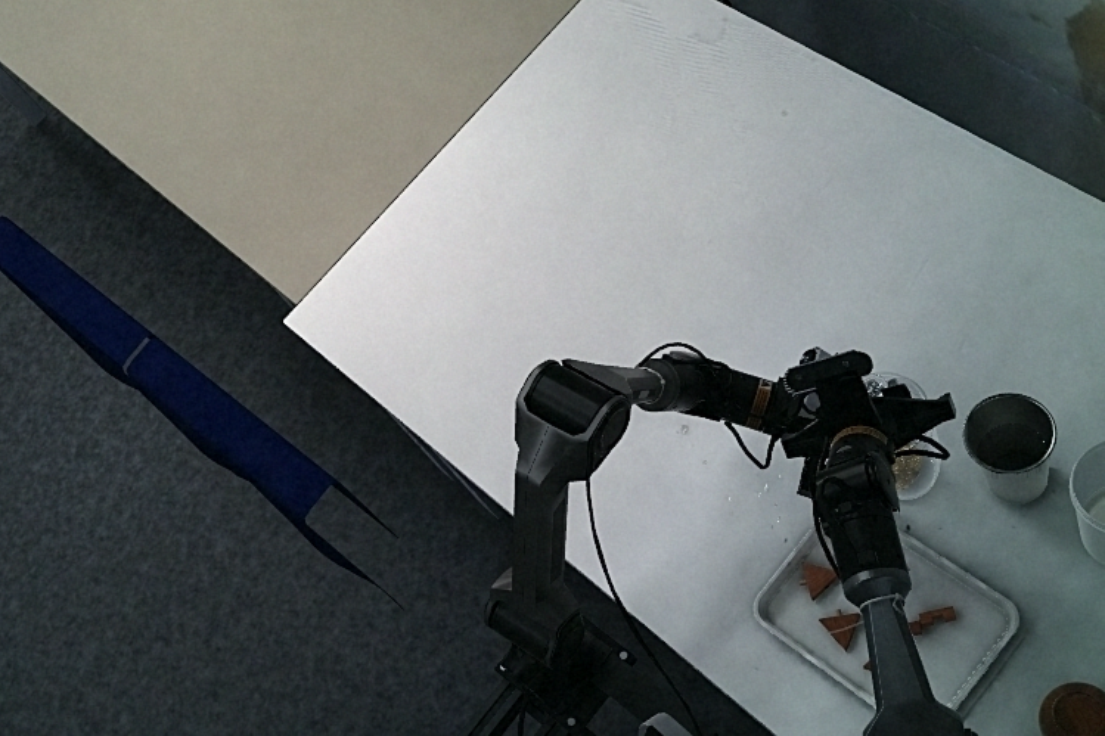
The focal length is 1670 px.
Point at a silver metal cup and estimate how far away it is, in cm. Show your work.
Position in the image: (1006, 450)
Edges: (979, 467), (1054, 422)
Span in the image = sqrt((1054 - 979)^2 + (467 - 422)^2) = 87 px
Physical span: about 8.7 cm
Distance = focal length * physical span / span in the image = 1670 * 8.7 / 87 = 167.0 cm
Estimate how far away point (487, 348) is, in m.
2.145
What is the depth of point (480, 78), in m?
2.352
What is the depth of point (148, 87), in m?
2.602
